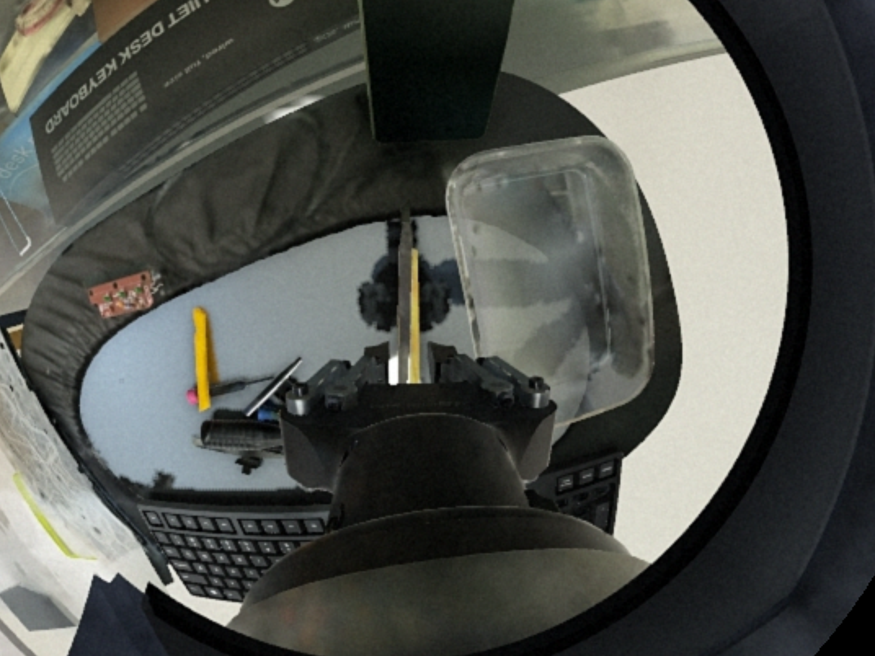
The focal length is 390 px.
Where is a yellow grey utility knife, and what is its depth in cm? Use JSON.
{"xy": [410, 281], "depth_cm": 24.9}
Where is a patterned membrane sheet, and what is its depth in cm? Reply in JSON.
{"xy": [57, 493], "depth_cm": 26.5}
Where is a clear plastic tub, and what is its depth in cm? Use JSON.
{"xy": [516, 217], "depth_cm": 24.0}
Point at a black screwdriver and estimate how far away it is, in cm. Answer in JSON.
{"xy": [219, 436], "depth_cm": 24.7}
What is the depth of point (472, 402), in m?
0.13
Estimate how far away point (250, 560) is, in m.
0.27
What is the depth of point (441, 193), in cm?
24.2
